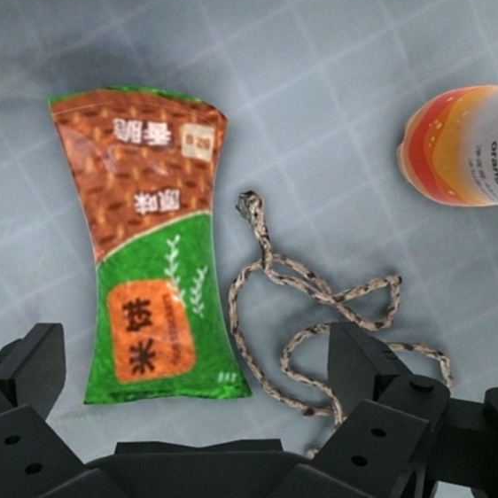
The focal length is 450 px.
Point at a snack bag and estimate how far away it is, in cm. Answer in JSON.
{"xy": [157, 142], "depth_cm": 24.3}
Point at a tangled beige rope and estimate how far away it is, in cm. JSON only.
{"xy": [250, 206], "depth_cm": 28.0}
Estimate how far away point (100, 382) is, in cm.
27.2
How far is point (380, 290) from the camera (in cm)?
29.7
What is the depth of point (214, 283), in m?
0.273
